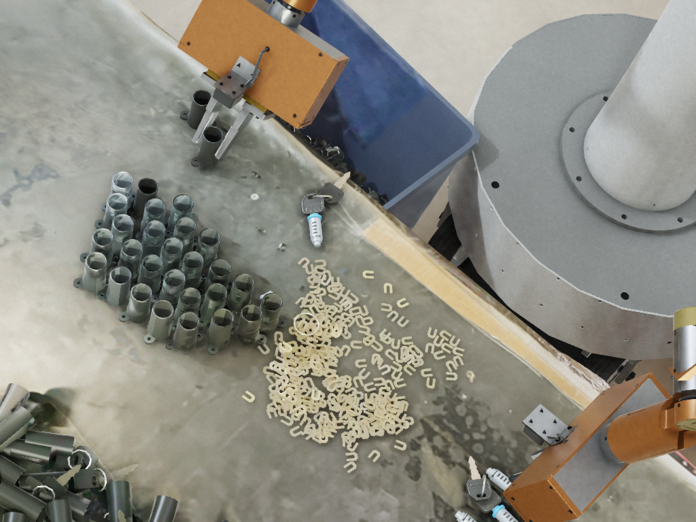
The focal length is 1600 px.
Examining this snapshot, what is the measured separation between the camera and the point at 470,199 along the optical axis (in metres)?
2.380

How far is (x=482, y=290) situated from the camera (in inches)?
67.41

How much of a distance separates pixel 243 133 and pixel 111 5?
0.717ft

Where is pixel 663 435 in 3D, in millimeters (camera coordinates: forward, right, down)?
(1325, 261, 144)

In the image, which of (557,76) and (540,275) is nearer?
(540,275)

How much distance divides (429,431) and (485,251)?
0.793m

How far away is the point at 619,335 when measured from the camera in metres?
2.340

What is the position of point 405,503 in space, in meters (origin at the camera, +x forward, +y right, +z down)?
(1.575, 0.056, 0.239)

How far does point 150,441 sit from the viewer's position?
1.557m

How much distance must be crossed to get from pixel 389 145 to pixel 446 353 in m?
0.877

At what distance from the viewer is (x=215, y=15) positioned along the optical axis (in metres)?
1.642

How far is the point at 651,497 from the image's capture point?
5.347 feet

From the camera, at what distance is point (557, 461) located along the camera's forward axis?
55.81 inches

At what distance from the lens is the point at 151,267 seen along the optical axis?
162.7 cm

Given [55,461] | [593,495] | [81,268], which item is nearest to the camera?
[593,495]

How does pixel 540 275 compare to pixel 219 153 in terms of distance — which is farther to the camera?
pixel 540 275

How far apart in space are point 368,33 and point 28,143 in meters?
0.820
